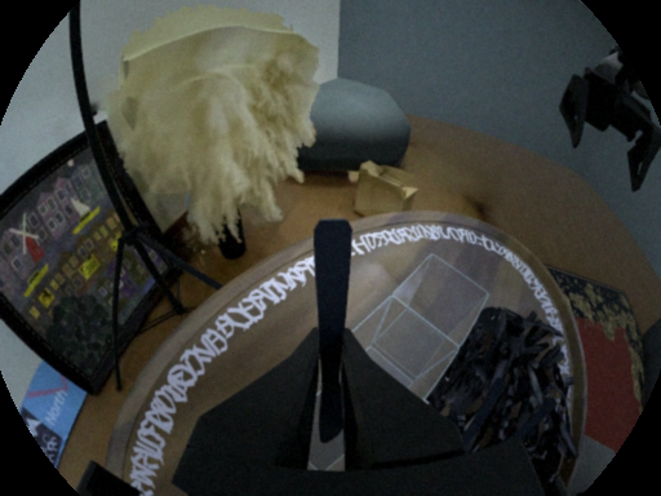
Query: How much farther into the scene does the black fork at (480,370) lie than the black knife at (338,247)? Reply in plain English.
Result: The black fork at (480,370) is farther by 128 mm.
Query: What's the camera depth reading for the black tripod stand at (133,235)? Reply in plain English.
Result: 390 mm.
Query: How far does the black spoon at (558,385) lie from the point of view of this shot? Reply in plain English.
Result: Estimated at 190 mm.
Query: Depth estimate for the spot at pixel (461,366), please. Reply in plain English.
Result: 217 mm from the camera.
